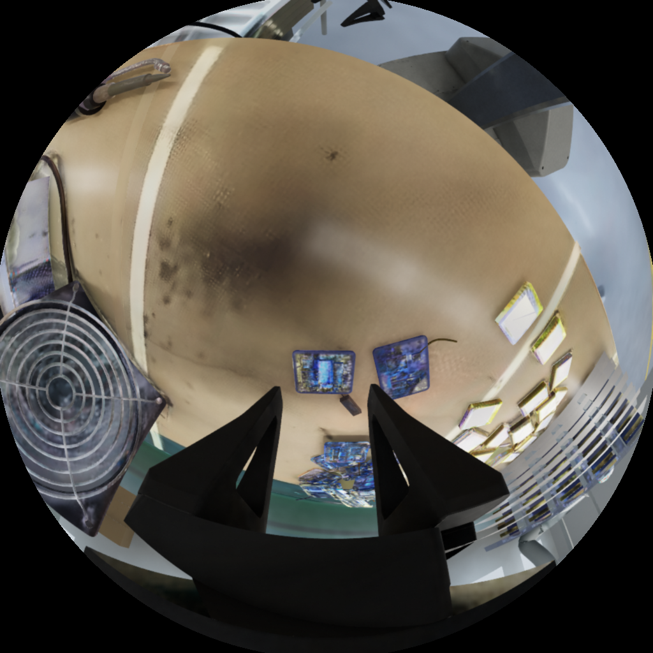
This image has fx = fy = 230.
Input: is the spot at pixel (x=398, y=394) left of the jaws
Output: no
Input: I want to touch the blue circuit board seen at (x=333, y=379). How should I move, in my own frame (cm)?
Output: 0.4 cm right, then 0.0 cm up, then 1.2 cm forward
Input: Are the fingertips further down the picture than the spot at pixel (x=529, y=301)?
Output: yes
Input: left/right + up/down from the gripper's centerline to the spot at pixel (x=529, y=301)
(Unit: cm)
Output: 11.7 cm right, then 5.1 cm up
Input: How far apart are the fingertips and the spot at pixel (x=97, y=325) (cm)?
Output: 16.7 cm
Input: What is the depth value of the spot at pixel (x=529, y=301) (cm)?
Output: 9.4 cm
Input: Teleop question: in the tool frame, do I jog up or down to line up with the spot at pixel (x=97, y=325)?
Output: up
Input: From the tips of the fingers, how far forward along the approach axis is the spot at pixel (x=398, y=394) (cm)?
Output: 1.3 cm
